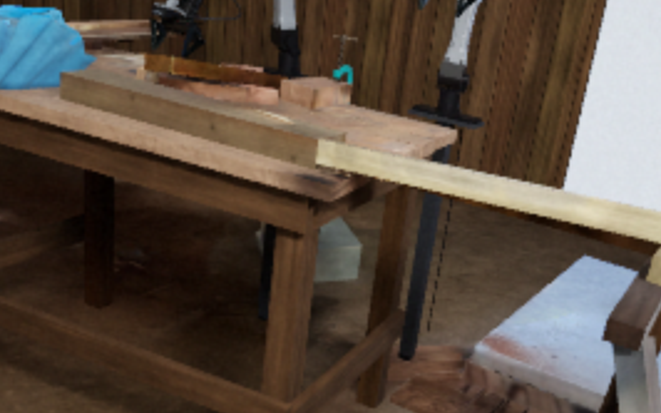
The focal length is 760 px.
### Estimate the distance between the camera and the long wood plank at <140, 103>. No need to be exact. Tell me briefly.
It's 1.7 m away.

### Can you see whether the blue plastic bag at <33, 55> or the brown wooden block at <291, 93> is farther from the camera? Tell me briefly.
The brown wooden block is deeper.

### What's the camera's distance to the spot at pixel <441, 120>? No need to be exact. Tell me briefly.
That's 2.2 m.

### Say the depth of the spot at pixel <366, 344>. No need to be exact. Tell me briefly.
Around 2.0 m.

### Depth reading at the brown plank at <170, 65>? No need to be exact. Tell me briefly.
Maybe 1.9 m.

